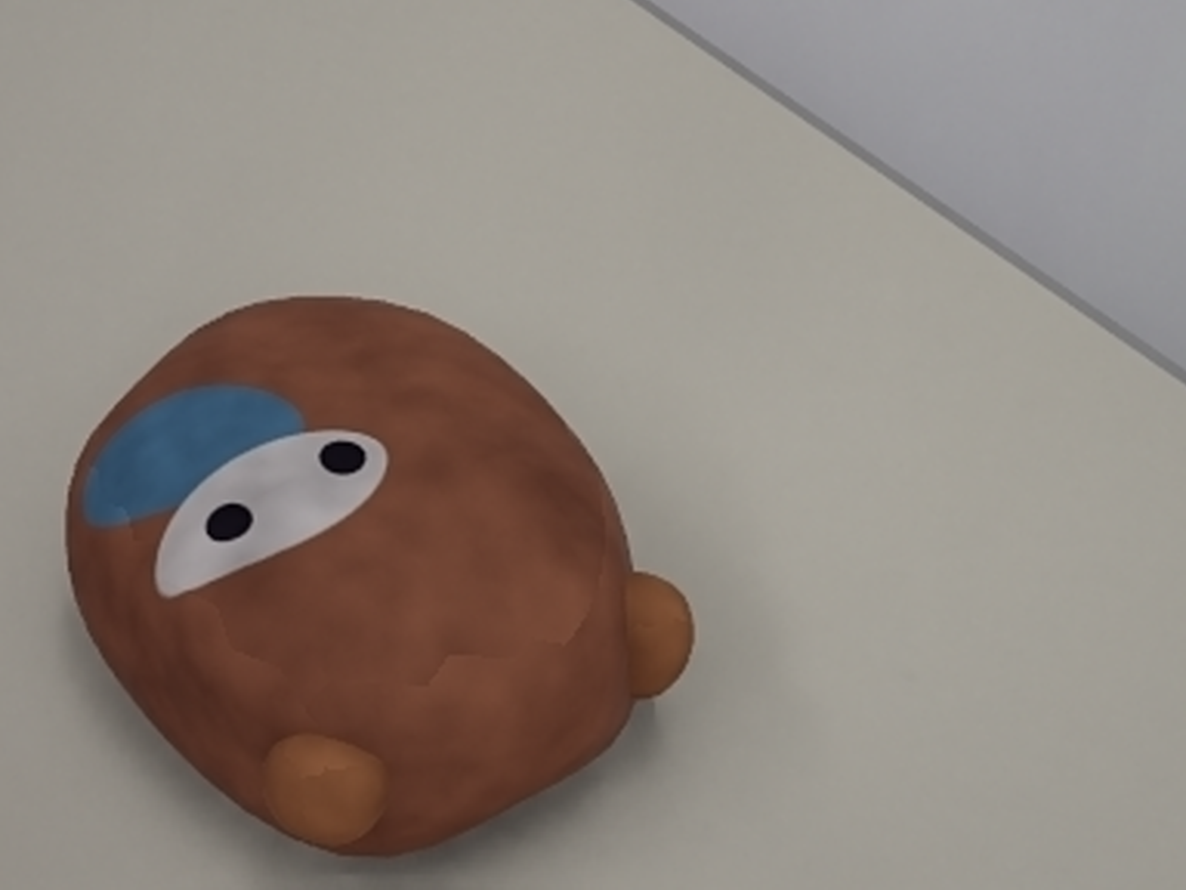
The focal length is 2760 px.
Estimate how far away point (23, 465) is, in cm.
46.5
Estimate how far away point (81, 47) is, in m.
0.57
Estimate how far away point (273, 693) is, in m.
0.37
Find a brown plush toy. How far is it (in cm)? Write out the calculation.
Location: (471, 628)
Opposite edges: (161, 732), (557, 414)
Size in pixels = sqrt((557 - 161)^2 + (732 - 414)^2) = 508 px
True size ≈ 7.3 cm
Depth = focal length * true size / size in pixels = 2760 * 7.3 / 508 = 39.7 cm
